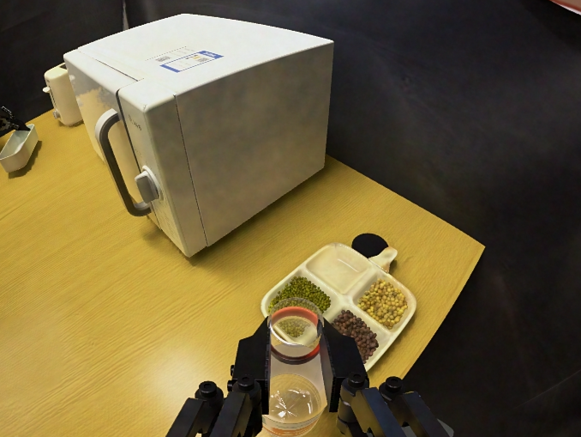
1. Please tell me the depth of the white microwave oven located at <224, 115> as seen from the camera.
36.0 cm or so.
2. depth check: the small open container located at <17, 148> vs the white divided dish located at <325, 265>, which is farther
That would be the small open container.
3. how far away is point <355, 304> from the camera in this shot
About 40.9 cm from the camera.
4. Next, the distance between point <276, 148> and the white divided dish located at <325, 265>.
About 18.3 cm, straight-line.
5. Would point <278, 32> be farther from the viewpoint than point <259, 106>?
Yep.
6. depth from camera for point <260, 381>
That's 10.9 cm.
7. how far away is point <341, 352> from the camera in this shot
Looks like 12.5 cm.
